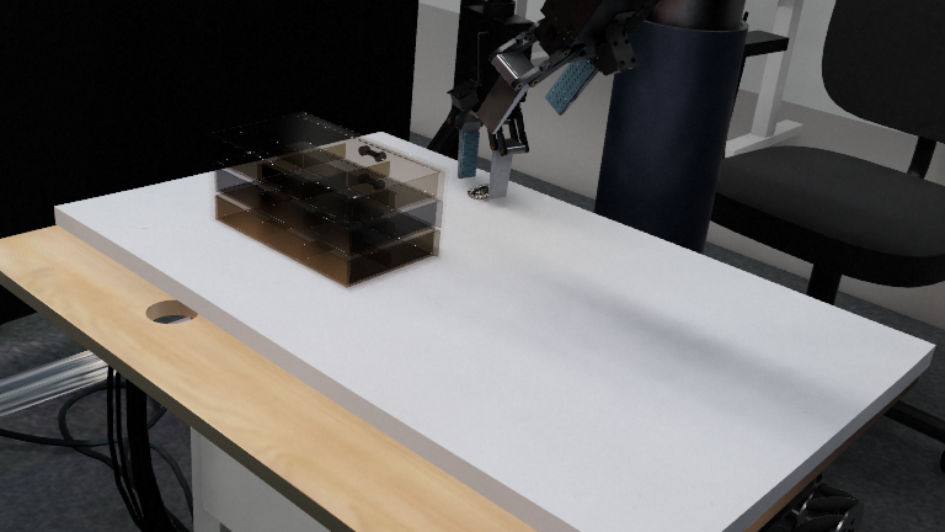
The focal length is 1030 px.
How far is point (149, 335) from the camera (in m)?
0.94
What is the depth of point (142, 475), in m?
1.28
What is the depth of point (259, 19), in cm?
233.0
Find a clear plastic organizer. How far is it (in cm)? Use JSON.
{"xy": [338, 190], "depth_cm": 97.9}
